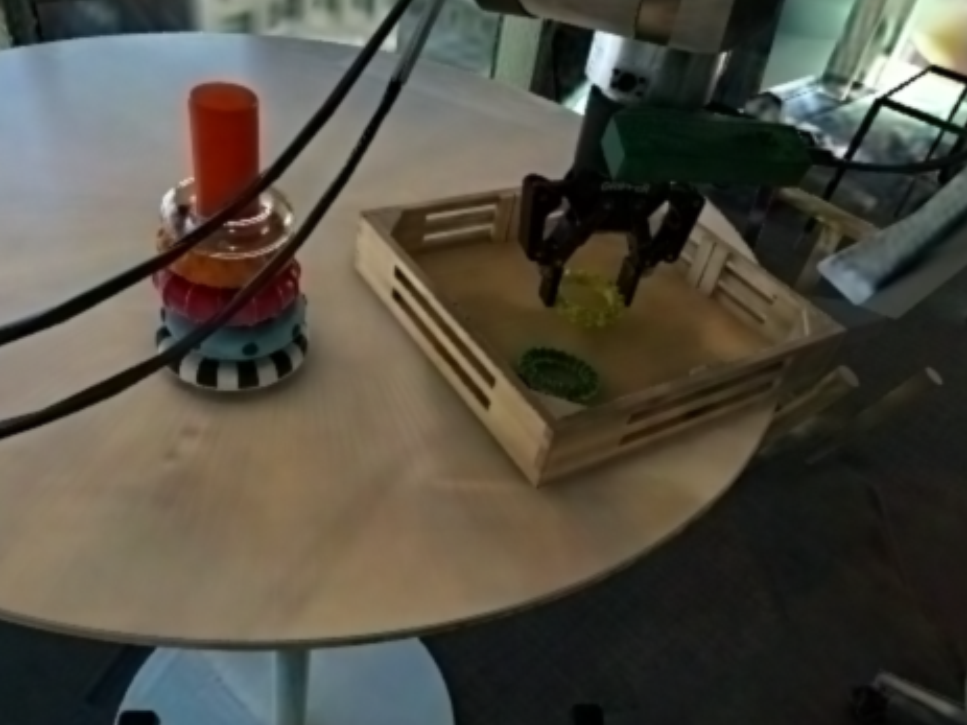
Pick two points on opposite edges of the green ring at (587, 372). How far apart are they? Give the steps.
Actual size ≈ 6.4 cm
Edge pixels: (518, 357), (597, 389)
Size in the image = √((597 - 518)² + (389 - 357)²) = 85 px
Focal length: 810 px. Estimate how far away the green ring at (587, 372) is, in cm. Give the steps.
Distance from the camera = focal length × actual size / size in the image = 810 × 6.4 / 85 = 61.0 cm
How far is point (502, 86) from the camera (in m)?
1.080
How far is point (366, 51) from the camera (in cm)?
34.1
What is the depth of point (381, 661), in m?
1.569
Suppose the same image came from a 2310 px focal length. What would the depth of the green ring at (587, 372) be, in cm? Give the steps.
Distance from the camera = focal length × actual size / size in the image = 2310 × 6.4 / 85 = 173.9 cm
